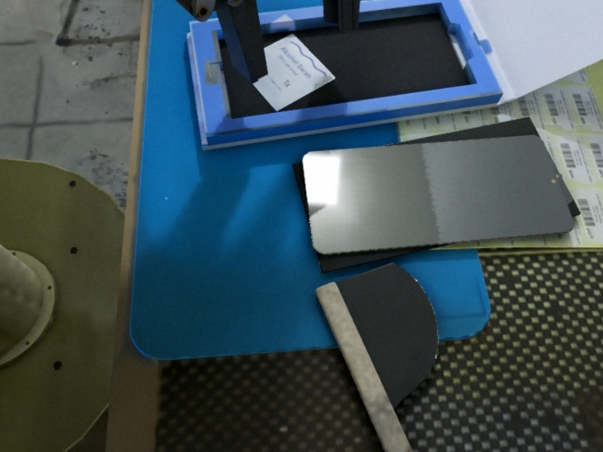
How far is the white alcohol swab packet at (285,84) from where the picture was taken?
[A] 359 mm
[B] 611 mm
[A]
What's the camera's distance to the black rectangular sheet at (478,132)?
[A] 351 mm
[B] 198 mm
[C] 111 mm
[D] 63 mm
[A]
Give me the depth of the surface at (276,164).
[A] 197 mm
[B] 340 mm
[C] 114 mm
[D] 66 mm
[B]
